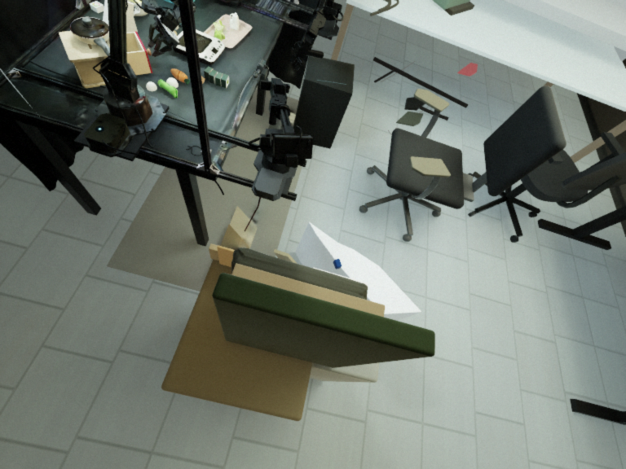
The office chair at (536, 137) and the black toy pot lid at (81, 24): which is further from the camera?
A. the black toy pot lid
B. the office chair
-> B.
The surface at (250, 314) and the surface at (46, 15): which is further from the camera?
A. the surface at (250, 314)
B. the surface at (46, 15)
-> B.
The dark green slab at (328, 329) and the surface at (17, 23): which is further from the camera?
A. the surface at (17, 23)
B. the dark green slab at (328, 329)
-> A.
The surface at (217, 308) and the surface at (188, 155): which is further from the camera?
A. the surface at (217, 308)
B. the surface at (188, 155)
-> B.
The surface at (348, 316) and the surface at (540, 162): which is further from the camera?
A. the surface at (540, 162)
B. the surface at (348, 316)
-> A.
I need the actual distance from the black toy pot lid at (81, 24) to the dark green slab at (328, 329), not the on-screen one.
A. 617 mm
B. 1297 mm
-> B.
